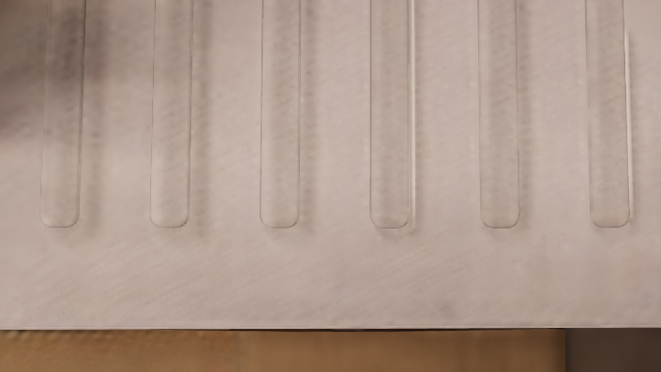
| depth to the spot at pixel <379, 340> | 25 cm |
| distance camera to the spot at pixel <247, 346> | 26 cm |
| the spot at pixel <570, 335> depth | 25 cm |
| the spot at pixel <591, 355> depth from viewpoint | 23 cm |
